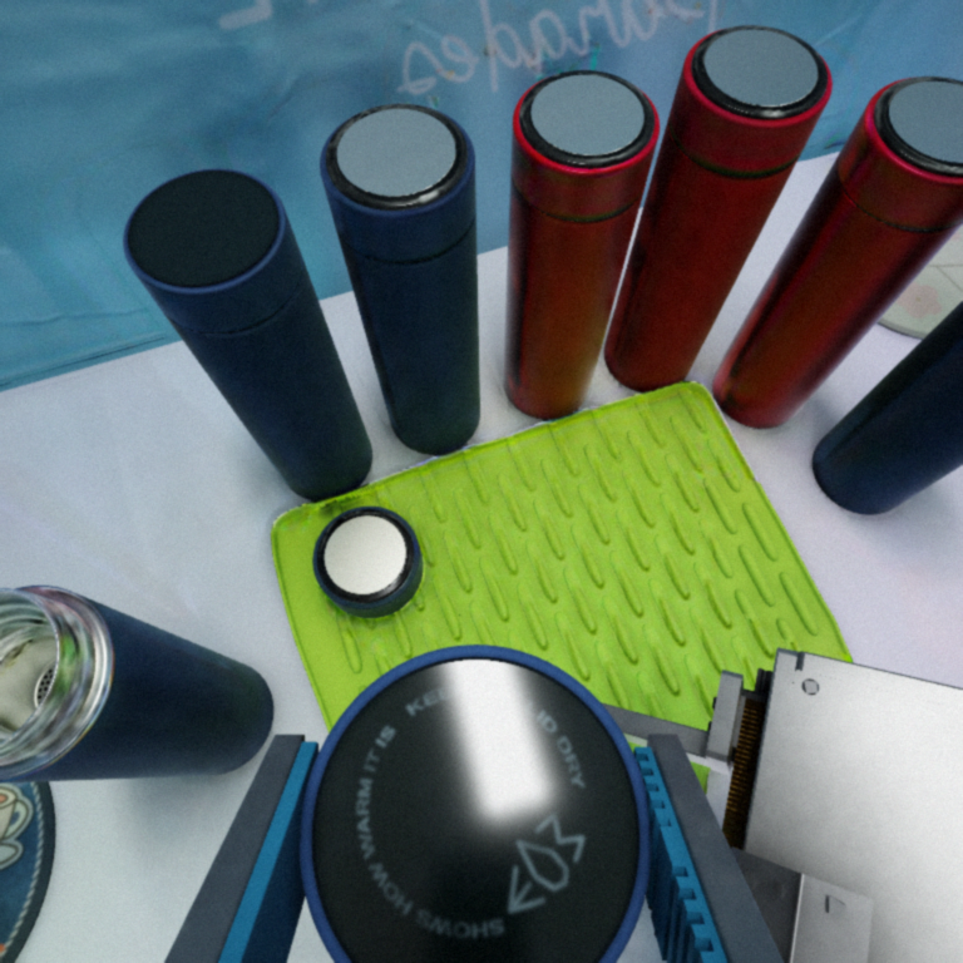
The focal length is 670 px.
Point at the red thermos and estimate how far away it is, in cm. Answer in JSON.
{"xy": [671, 314], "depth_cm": 39.7}
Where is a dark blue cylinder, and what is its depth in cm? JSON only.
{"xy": [409, 798], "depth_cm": 12.2}
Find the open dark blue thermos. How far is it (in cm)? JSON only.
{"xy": [102, 712], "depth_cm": 22.2}
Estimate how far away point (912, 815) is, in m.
0.174
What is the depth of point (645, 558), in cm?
42.8
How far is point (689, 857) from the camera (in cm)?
10.8
